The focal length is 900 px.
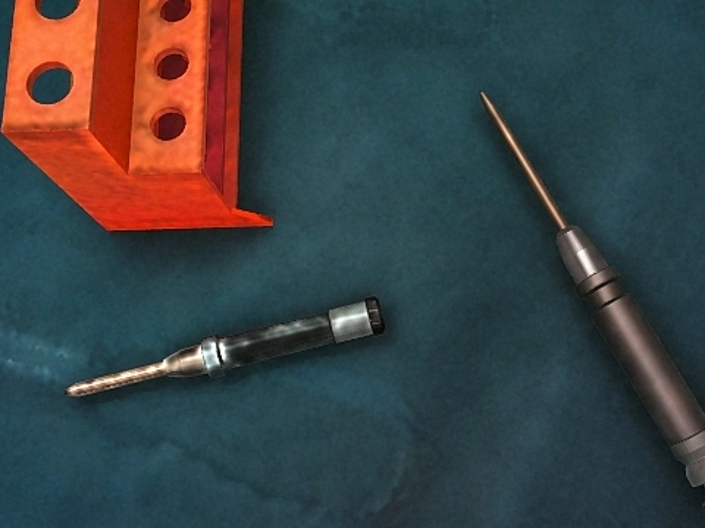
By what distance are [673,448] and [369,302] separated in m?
0.107

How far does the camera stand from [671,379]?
28.0 centimetres

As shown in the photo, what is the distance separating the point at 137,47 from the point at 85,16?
3.4 cm

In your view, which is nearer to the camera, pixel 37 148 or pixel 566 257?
pixel 37 148

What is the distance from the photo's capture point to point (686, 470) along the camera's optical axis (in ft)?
0.916

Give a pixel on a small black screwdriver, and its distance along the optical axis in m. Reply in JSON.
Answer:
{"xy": [367, 320], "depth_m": 0.296}

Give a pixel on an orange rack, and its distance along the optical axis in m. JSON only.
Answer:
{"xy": [154, 94], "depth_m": 0.280}

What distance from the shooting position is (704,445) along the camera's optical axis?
0.898 feet

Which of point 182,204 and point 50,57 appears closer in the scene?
point 50,57

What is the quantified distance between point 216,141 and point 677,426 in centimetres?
17.4

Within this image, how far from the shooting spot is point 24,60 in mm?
249

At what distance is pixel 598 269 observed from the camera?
0.961 feet

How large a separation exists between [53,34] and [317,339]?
0.122 m

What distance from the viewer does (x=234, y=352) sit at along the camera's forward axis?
297mm

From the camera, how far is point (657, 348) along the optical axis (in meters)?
0.284

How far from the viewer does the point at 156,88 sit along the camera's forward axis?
280mm

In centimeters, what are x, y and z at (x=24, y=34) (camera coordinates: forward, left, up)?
(25.1, 9.0, 6.3)

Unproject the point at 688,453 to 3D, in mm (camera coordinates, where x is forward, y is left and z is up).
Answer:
(275, -104, -59)

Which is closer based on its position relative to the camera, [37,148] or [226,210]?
[37,148]
